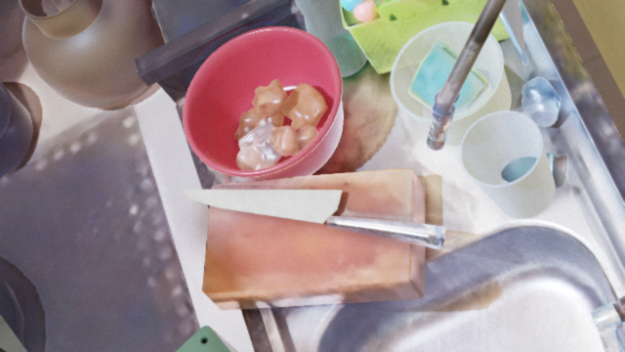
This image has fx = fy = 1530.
Give the depth of the wooden cutting board at (338, 258) relative to the camera. Give it in m. -> 1.70 m from the camera.
What is the depth value of the chef knife at (284, 201) in m? -> Roughly 1.74 m from the viewpoint.
Please tell me the depth of the translucent plastic cup at (532, 191) as seen from the camera. Give it in m. -> It's about 1.65 m away.
Check: point (550, 331) nearer than 1 m to camera? -> no
how far the chef knife at (284, 201) from the translucent plastic cup at (532, 191)
Give it in m. -> Just about 0.29 m.
